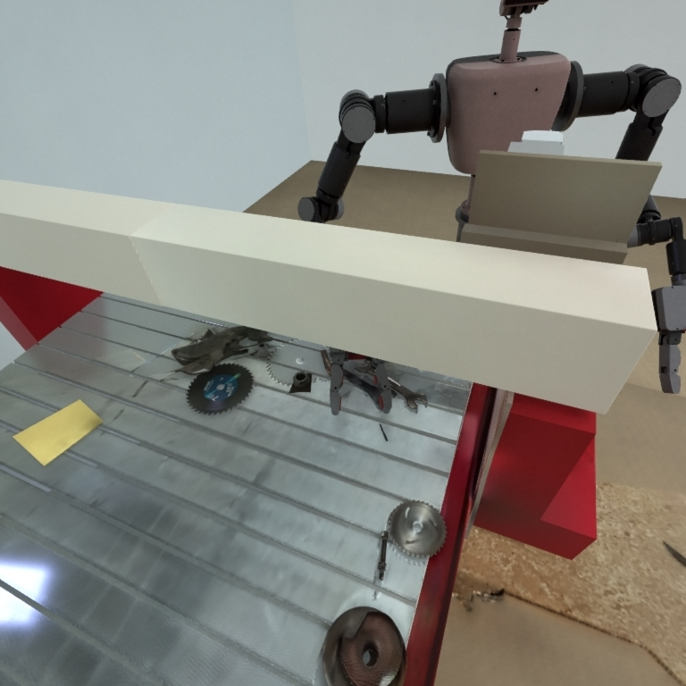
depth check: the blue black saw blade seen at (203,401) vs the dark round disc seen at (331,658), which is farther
The blue black saw blade.
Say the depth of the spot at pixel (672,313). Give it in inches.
~40.3 inches.
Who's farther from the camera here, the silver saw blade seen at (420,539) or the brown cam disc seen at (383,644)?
The silver saw blade.
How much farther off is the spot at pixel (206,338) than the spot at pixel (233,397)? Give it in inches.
~7.1 inches.
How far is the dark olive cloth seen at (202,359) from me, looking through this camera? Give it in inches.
~47.4 inches.
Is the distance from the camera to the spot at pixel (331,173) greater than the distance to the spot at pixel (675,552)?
No.
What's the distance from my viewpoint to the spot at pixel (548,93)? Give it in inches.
~40.3 inches.
